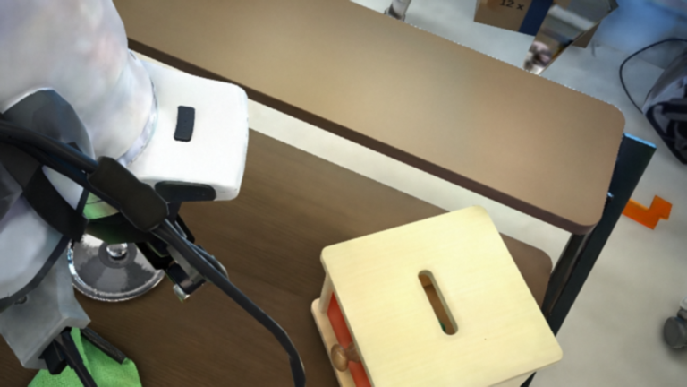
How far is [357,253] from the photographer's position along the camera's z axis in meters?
0.618

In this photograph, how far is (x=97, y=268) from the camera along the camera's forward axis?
696 millimetres

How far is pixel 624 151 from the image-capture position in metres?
0.703

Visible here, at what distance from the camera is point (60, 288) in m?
0.402

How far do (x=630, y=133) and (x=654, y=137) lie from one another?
0.059m

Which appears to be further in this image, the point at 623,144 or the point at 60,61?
the point at 623,144

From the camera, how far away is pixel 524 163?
67.0 centimetres

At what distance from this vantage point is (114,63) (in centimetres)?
34.4

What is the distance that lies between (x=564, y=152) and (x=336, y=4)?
0.261m

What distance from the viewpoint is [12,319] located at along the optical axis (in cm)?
40.1

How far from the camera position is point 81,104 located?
335 mm

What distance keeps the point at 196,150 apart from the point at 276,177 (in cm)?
37.6

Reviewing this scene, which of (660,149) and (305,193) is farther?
(660,149)

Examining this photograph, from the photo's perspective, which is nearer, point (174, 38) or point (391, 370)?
point (391, 370)

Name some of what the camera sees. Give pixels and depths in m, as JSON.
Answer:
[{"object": "wooden box", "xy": [361, 269], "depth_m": 0.611}]

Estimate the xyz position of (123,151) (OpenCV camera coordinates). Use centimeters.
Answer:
(-11.0, -2.1, 38.2)

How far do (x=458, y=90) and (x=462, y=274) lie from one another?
18.2 centimetres

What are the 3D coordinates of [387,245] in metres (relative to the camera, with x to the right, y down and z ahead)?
(0.036, 0.042, 0.626)
